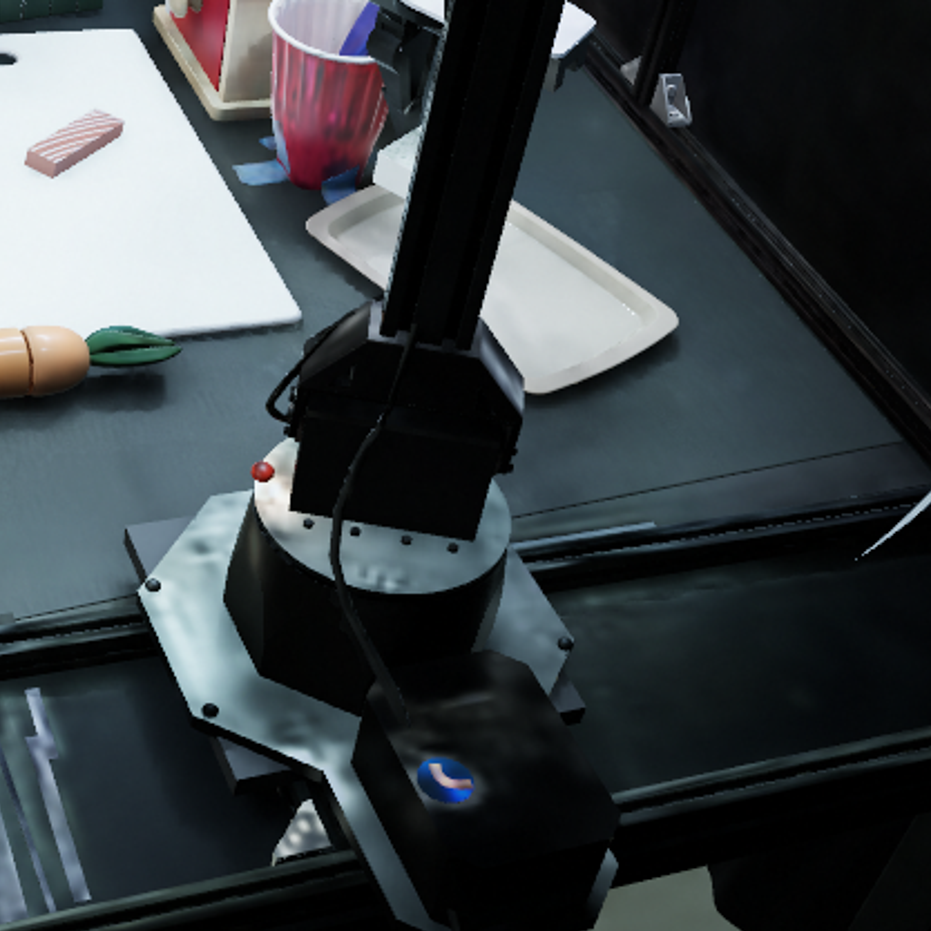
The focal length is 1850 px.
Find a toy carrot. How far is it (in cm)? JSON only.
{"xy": [65, 365], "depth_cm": 104.6}
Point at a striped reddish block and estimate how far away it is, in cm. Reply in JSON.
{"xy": [99, 130], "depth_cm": 125.0}
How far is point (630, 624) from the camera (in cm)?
100.0
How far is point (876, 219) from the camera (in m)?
1.184
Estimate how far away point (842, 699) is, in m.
0.981
